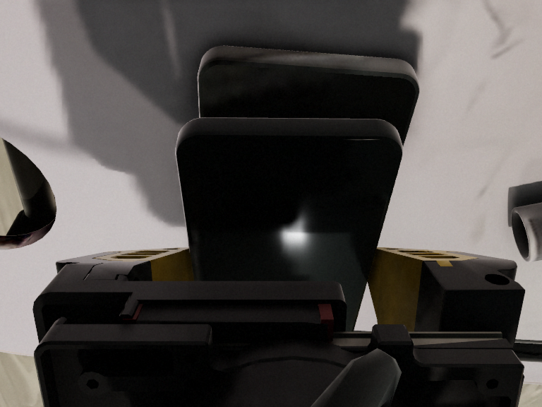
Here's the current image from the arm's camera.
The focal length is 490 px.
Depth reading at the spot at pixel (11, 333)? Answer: I'd estimate 30.8 cm.
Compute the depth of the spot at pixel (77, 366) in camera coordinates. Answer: Somewhere near 10.1 cm.
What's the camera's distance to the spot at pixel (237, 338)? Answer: 10.2 cm.
